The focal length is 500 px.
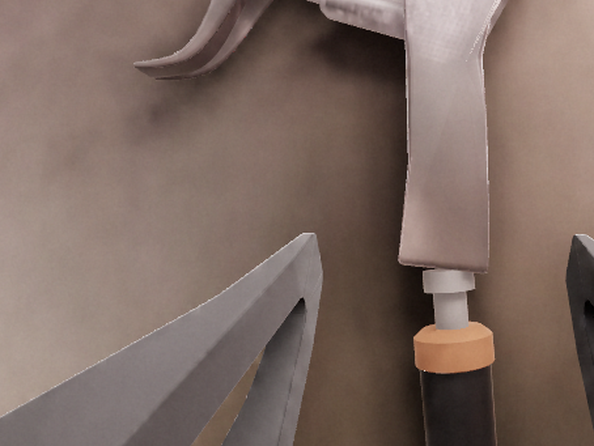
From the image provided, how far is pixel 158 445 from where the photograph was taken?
0.064 meters

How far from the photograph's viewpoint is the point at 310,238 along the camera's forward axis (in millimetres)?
113

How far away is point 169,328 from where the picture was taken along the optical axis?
80 millimetres

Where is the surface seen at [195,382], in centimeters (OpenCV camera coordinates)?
(-1.1, 1.9, 7.0)

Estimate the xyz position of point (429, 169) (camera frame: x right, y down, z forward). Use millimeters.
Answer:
(35, -15, 124)

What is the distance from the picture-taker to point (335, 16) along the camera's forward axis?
0.139 meters

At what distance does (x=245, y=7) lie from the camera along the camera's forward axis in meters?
0.155

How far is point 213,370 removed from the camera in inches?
2.92

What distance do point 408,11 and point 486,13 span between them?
2.1 centimetres

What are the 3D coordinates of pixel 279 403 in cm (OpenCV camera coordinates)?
(-0.1, 3.3, 10.3)

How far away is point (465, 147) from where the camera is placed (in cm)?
12.2

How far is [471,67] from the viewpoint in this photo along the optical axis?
0.399 feet

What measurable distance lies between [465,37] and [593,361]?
0.086 meters

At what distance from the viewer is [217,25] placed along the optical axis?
0.466 ft
